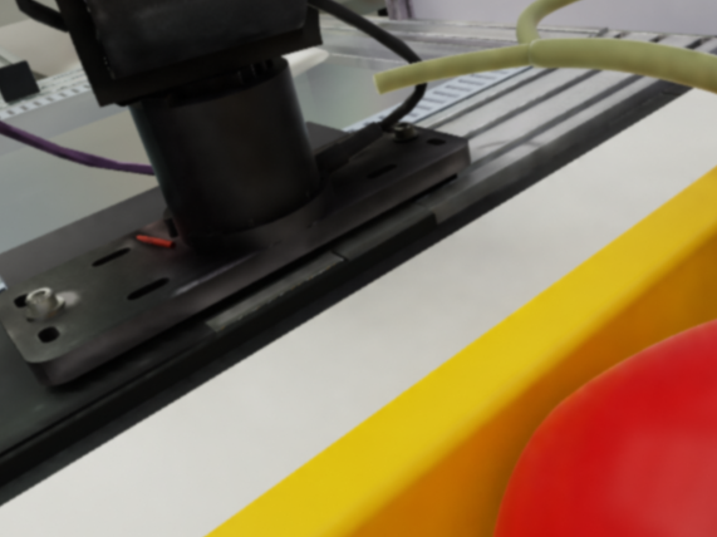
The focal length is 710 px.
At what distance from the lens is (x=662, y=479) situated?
0.068 metres

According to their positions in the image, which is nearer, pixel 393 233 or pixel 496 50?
pixel 496 50

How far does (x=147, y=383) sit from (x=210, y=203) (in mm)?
68

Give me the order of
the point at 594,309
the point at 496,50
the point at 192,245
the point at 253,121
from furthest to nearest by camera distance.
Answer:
the point at 192,245, the point at 253,121, the point at 496,50, the point at 594,309

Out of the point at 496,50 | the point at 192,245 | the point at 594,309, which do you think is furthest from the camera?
the point at 192,245

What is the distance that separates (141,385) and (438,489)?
0.171 meters

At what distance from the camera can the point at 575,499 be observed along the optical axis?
7.5cm

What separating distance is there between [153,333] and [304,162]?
0.085 m

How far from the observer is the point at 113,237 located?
13.18 inches

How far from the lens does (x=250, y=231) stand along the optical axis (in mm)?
271

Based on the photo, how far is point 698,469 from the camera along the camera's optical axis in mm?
66

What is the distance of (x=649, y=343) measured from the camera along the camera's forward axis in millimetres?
119

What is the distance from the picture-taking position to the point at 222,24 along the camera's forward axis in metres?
0.228

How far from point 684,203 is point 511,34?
1.365 feet

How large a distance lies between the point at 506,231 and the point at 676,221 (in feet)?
0.455

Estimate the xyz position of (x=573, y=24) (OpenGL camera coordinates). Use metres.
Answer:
(0.159, 0.181, -0.506)

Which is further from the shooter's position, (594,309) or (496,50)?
(496,50)

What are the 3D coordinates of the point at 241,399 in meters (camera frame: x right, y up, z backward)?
(-0.034, -0.039, -0.218)

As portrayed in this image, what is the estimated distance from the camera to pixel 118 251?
0.301 metres

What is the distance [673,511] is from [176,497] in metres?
0.151

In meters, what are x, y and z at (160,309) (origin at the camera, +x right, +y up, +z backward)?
(-0.068, -0.014, -0.255)

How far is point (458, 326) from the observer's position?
8.78 inches

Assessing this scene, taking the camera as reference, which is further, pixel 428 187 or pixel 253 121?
pixel 428 187
